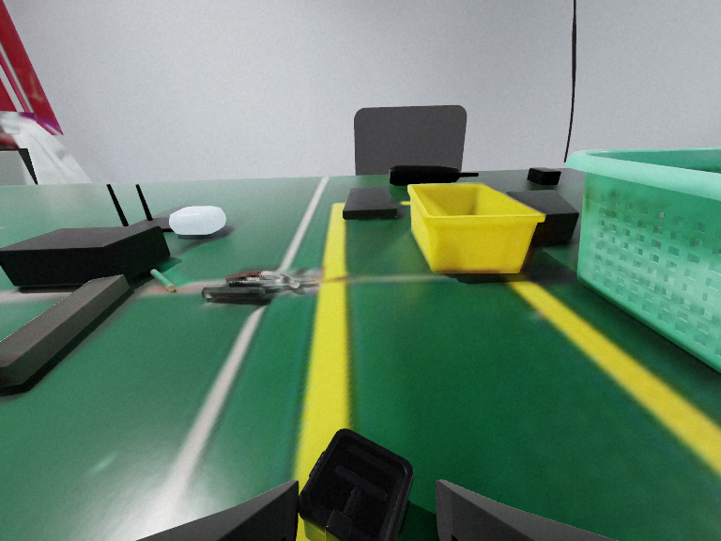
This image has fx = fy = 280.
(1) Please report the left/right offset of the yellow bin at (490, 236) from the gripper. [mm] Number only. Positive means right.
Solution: 111
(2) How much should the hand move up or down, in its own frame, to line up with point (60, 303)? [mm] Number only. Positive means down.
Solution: -62
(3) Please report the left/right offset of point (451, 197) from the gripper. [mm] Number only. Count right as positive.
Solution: 114
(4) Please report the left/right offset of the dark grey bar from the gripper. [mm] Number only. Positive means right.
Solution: -195
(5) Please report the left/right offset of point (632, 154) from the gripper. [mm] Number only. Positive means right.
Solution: 223
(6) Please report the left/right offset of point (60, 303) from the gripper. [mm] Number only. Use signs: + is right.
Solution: -220
